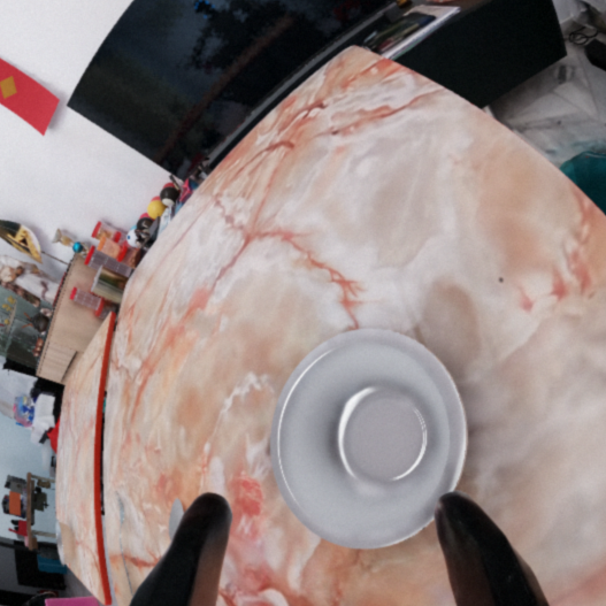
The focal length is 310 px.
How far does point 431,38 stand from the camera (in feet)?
1.975

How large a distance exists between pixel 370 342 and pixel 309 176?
0.253 m

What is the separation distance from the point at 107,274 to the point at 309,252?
138.6 centimetres

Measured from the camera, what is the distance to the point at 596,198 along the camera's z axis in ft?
1.834

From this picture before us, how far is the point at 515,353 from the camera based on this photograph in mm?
150

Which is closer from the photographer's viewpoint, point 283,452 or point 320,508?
point 320,508

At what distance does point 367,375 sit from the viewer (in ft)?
0.663

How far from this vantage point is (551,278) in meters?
0.146

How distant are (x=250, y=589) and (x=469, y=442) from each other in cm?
23.7

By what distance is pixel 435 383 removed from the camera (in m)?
0.140

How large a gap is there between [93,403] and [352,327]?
0.856 metres

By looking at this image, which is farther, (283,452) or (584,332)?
(283,452)

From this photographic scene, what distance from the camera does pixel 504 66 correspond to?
65.5 centimetres

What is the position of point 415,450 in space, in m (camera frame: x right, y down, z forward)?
(0.067, 0.090, 0.168)

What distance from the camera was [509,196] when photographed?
0.179 metres

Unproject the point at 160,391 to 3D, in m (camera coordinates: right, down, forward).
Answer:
(-0.215, 0.135, 0.431)

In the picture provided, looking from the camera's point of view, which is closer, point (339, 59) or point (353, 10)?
point (339, 59)
